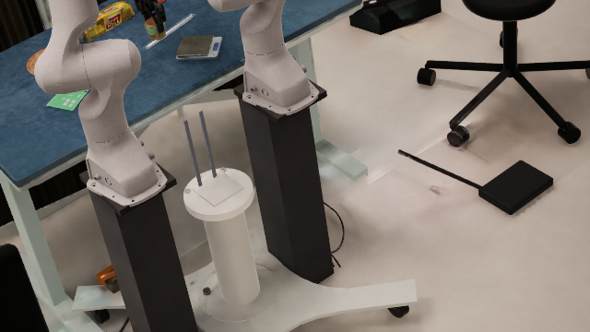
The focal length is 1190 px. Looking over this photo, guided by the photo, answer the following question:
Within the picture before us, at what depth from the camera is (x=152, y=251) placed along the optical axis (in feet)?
10.499

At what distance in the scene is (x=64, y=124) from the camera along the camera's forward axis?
3.297 meters

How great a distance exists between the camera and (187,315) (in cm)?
340.7

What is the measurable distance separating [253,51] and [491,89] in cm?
131.0

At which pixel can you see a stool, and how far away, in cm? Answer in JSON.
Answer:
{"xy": [513, 7], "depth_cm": 392.1}

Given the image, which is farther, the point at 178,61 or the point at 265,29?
the point at 178,61

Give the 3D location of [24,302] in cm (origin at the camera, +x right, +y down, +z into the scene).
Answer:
(-59.7, 30.0, 262.7)

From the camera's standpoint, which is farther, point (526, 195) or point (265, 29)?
point (526, 195)

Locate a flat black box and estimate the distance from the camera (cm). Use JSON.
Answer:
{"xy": [527, 184], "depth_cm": 390.3}

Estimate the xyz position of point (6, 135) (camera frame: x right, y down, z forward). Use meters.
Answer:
(-0.797, -0.085, 3.295)

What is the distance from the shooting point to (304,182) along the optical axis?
346.3 cm

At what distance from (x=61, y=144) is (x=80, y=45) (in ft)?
1.497

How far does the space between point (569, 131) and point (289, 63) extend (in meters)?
1.287

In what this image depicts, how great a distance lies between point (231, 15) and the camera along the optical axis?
362.1cm

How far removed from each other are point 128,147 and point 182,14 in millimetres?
796

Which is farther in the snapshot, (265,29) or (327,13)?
(327,13)

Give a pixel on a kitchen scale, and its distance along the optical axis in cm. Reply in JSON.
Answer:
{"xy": [188, 42], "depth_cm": 350.1}

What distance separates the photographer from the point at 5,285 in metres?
2.572

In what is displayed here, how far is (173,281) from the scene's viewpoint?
330.6 cm

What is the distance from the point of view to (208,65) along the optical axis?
3.432m
